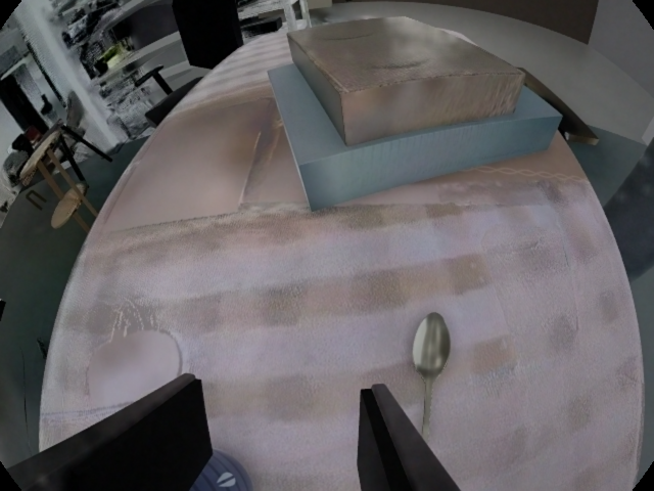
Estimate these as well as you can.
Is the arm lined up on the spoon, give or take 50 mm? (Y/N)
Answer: N
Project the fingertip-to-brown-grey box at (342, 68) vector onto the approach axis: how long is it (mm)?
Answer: ~99 mm
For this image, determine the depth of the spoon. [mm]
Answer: ~169 mm
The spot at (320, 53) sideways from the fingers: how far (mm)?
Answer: right 7 mm
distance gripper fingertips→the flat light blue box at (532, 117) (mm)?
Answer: ~333 mm
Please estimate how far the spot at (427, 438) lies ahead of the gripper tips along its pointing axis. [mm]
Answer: ~77 mm
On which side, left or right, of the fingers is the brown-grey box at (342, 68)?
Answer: right
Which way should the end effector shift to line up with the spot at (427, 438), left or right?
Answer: right
